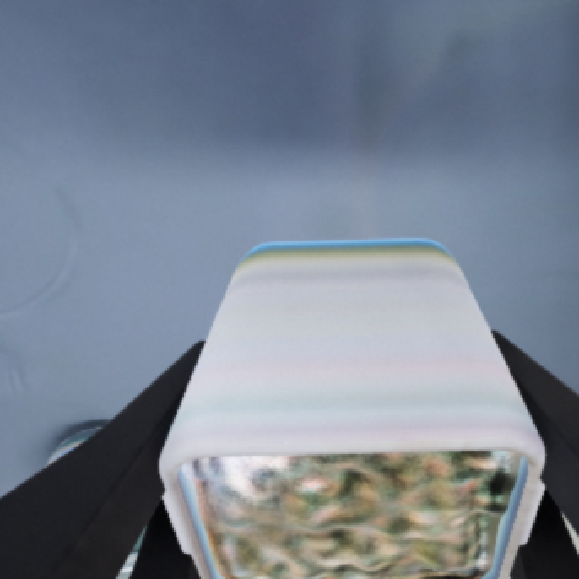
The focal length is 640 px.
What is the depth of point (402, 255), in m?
0.107
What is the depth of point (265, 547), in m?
0.097
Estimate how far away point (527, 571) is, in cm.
8.9
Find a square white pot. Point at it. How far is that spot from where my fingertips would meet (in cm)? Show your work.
Where the fingertips would meet: pixel (347, 362), depth ≈ 11.4 cm
Square white pot: pixel (333, 367), depth ≈ 8.6 cm
Forward = object depth - fingertip depth = 8.6 - 11.4 = -2.8 cm
Right of the fingertips ≈ -0.2 cm
Down from the fingertips ≈ -0.6 cm
Straight-line distance = √(forward² + right² + down²) = √((-2.8)² + (-0.2)² + (-0.6)²) = 2.9 cm
